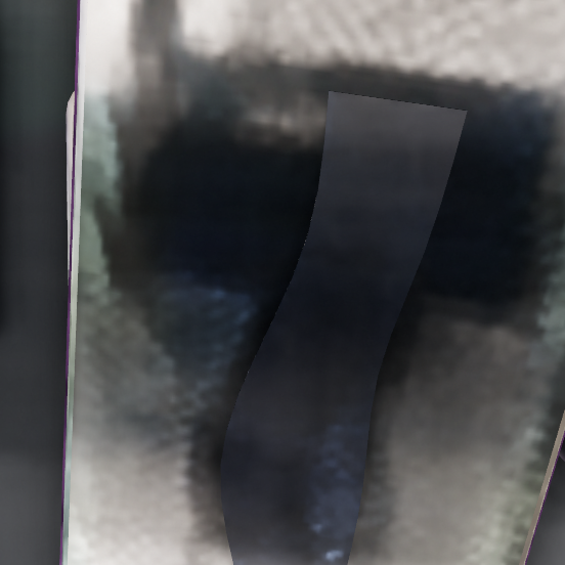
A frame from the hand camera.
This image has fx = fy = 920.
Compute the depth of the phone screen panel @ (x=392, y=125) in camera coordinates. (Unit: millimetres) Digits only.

118

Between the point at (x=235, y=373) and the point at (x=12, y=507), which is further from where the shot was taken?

point at (x=12, y=507)

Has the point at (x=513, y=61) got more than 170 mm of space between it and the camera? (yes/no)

No

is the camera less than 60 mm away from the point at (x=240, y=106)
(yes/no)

No

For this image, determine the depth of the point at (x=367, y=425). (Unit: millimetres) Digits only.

138

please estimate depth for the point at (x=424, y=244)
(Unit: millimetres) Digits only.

124

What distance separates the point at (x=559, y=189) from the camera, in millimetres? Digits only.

121

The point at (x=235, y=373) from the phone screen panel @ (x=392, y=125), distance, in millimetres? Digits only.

44

